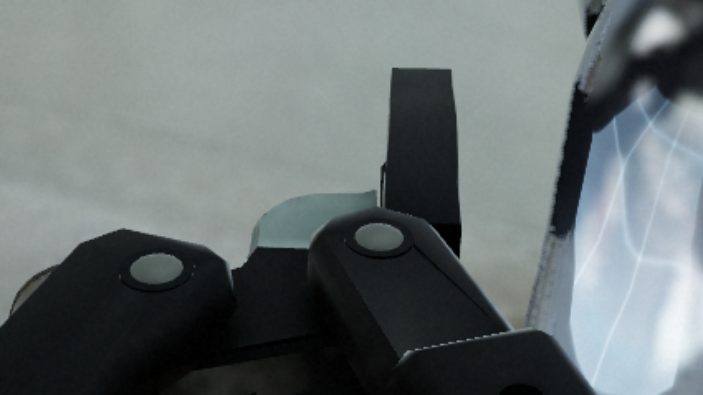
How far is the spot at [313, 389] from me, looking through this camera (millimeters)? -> 117 millimeters
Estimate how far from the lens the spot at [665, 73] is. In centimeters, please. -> 13 centimeters
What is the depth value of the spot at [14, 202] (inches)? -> 14 inches
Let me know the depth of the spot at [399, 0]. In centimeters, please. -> 42 centimeters
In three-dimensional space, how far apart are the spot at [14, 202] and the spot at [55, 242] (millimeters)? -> 15 millimeters
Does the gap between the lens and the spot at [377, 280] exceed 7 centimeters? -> Yes
